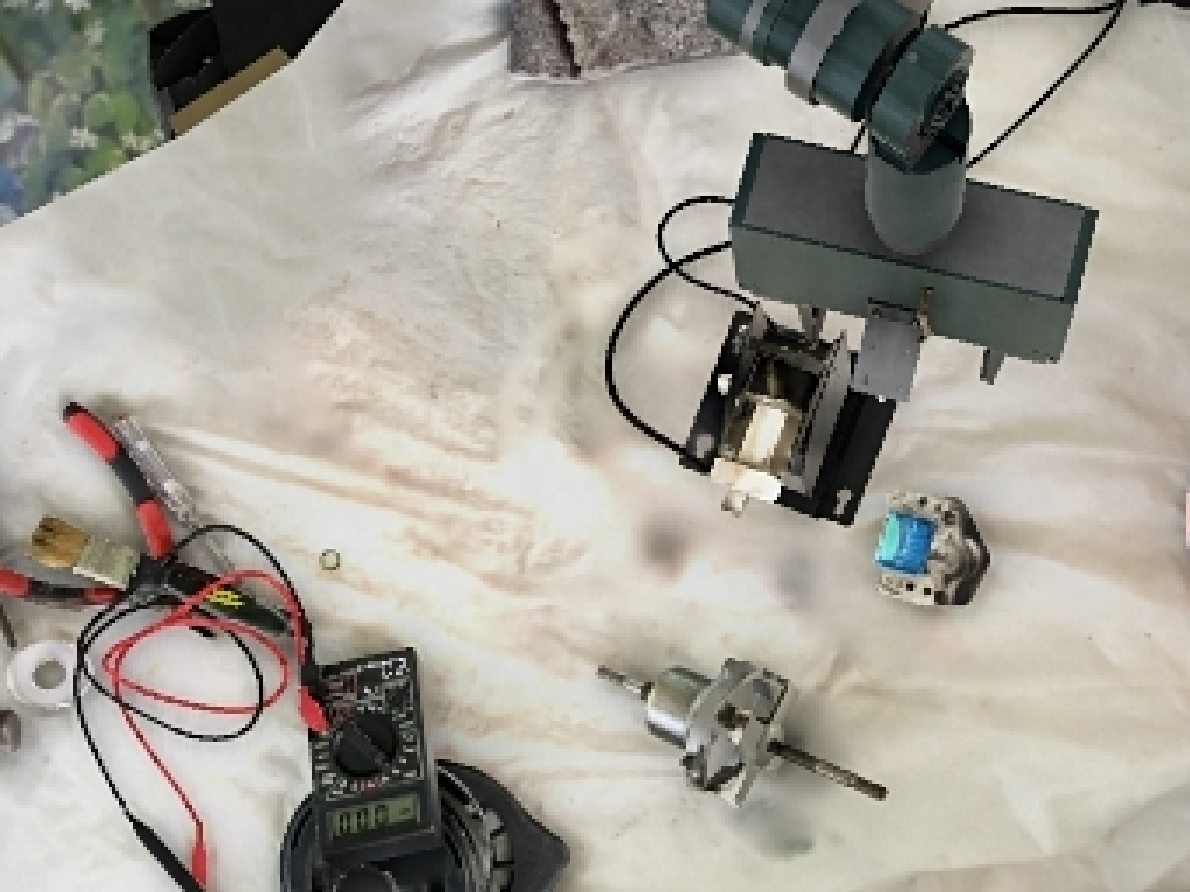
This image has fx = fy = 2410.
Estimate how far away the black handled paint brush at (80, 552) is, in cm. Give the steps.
Real span ≈ 7.0 cm
Edge pixels: (31, 533), (141, 576)
Apparent span = √((141 - 31)² + (576 - 533)²) = 118 px
Depth = focal length × real span / apparent span = 2410 × 7.0 / 118 = 143.0 cm
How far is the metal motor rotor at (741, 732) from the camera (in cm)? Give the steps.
Real span ≈ 8.2 cm
Edge pixels: (686, 780), (796, 686)
Apparent span = √((796 - 686)² + (780 - 686)²) = 145 px
Depth = focal length × real span / apparent span = 2410 × 8.2 / 145 = 136.3 cm
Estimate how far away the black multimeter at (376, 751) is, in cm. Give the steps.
Real span ≈ 7.2 cm
Edge pixels: (311, 759), (433, 745)
Apparent span = √((433 - 311)² + (759 - 745)²) = 123 px
Depth = focal length × real span / apparent span = 2410 × 7.2 / 123 = 141.1 cm
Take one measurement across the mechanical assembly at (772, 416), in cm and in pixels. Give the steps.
Real span ≈ 10.7 cm
Edge pixels: (707, 391), (877, 456)
Apparent span = √((877 - 707)² + (456 - 391)²) = 182 px
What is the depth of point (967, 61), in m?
0.88
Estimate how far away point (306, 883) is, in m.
1.39
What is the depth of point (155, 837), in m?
1.43
